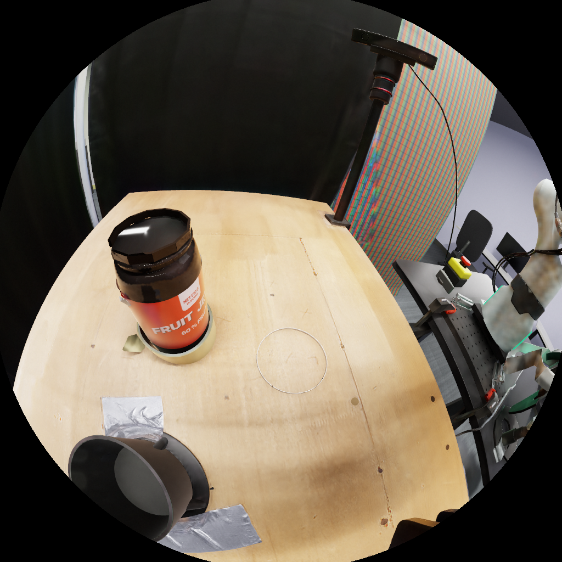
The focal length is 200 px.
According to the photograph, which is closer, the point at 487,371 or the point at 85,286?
the point at 85,286

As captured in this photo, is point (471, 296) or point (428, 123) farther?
point (428, 123)

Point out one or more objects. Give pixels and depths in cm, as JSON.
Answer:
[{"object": "black holder", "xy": [179, 475], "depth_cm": 7.9}, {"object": "jar", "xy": [146, 264], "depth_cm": 9.6}, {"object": "beige tape roll", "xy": [207, 345], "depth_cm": 18.1}]

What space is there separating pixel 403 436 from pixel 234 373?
208 mm

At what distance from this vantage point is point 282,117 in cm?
38.6

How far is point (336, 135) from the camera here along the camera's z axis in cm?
45.4

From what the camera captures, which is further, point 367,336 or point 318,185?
point 318,185

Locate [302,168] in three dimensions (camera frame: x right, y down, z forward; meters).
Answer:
(0.065, -0.335, 0.530)

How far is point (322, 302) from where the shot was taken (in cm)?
27.4

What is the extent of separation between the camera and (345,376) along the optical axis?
0.20 m

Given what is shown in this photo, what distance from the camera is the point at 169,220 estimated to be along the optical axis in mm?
130

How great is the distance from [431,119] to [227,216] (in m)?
1.05

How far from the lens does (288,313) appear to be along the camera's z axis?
0.25 meters

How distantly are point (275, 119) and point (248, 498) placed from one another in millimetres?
659

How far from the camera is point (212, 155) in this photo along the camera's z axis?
432 millimetres

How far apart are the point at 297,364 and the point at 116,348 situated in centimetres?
20.5

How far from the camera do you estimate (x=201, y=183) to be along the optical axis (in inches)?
18.91

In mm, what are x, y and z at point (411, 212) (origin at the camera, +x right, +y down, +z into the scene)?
(739, -387, 918)
